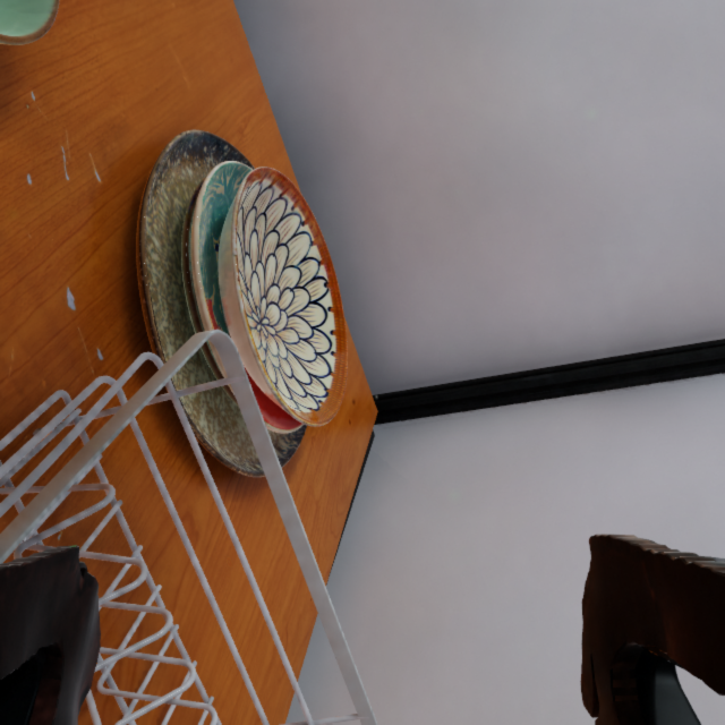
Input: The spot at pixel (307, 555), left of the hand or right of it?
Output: Left.
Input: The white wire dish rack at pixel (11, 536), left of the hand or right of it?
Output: Left.
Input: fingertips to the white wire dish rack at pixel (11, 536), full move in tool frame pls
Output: Left by 10.6 cm, down by 6.0 cm and forward by 15.1 cm.
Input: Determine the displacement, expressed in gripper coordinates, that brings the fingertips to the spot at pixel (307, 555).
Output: Left by 2.8 cm, down by 15.5 cm and forward by 33.7 cm.
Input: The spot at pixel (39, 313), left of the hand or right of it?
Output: Left.
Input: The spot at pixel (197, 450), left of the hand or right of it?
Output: Left.
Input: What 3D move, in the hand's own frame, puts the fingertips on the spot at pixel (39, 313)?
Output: Left by 17.7 cm, down by 2.1 cm and forward by 36.1 cm.
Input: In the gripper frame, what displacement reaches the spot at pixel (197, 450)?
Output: Left by 8.5 cm, down by 8.9 cm and forward by 32.5 cm.
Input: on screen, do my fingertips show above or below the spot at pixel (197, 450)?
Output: Below.
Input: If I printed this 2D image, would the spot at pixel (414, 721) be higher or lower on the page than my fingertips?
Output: Lower.
